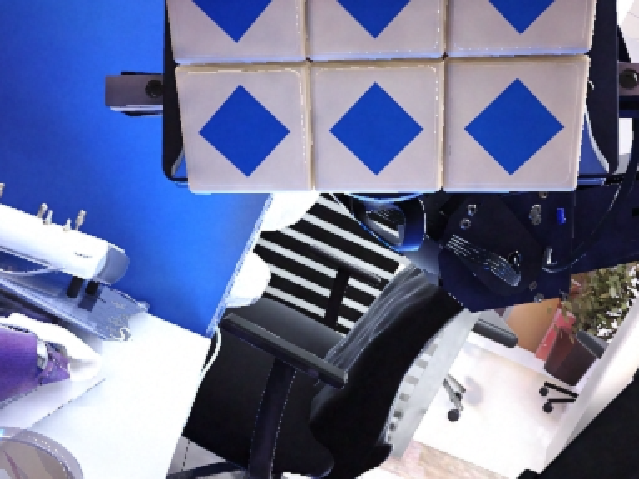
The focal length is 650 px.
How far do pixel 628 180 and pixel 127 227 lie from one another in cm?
64.4

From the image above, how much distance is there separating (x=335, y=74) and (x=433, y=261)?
225 millimetres

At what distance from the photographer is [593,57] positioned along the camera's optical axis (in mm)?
175

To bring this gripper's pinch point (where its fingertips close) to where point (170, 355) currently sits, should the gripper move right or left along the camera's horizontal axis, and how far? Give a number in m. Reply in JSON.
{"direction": "left", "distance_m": 0.166}

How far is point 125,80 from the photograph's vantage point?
0.659 feet

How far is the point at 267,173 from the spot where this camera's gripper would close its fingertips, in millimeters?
38

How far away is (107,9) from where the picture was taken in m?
0.72

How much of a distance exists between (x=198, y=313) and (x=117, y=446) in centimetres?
28.0

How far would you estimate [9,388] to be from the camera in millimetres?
477

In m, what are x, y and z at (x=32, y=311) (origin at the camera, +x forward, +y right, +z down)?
(0.583, -0.256, 0.065)

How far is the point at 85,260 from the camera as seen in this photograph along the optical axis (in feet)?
2.02

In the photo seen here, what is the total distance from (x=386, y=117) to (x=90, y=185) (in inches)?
28.71

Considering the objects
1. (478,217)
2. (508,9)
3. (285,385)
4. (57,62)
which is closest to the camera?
(508,9)

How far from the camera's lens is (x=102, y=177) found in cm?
76.3

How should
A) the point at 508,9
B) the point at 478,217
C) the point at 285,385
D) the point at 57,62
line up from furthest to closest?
the point at 285,385, the point at 57,62, the point at 478,217, the point at 508,9

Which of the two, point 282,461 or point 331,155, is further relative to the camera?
point 282,461

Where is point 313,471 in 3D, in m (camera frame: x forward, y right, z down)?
(1.211, -0.011, 0.433)

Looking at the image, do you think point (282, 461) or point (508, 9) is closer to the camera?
point (508, 9)

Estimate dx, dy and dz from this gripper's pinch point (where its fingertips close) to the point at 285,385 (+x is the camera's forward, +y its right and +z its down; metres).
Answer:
(1.049, -0.058, 0.236)

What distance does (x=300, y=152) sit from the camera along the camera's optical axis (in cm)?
9.5

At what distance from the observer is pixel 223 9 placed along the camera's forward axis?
89mm

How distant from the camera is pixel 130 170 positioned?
76.2 cm

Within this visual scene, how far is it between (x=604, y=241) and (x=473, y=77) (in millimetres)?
263

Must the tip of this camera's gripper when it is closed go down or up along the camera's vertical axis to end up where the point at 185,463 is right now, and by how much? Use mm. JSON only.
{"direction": "down", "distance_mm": 610}

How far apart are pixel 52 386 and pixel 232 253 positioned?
0.911 feet

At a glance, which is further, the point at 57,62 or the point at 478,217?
the point at 57,62

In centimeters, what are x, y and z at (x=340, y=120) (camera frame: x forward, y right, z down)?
(9.3, 0.3, -1.7)
